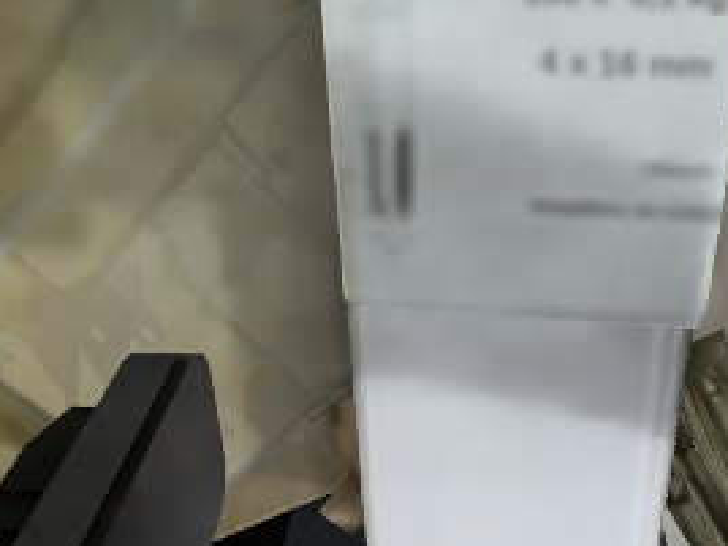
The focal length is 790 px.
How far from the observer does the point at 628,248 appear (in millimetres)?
79

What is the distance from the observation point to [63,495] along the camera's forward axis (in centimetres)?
6.9

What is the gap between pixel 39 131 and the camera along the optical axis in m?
0.117

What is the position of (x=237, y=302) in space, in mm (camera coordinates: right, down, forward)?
(-19, 4, 127)

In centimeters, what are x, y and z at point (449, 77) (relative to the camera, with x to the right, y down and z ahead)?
(0.8, -1.9, 7.2)

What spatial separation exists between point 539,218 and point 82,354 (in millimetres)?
87

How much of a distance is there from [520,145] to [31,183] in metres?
0.079

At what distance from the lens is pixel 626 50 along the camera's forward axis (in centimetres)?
6.8

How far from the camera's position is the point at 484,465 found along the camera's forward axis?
9.8 cm

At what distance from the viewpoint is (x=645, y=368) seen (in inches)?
3.47

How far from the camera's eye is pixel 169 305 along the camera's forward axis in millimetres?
129

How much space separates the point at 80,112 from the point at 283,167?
29 mm

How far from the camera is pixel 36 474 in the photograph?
77mm

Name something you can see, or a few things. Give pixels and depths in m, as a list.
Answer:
- small white carton [503, 28]: 0.069 m

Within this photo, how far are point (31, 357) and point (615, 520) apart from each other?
0.094 m
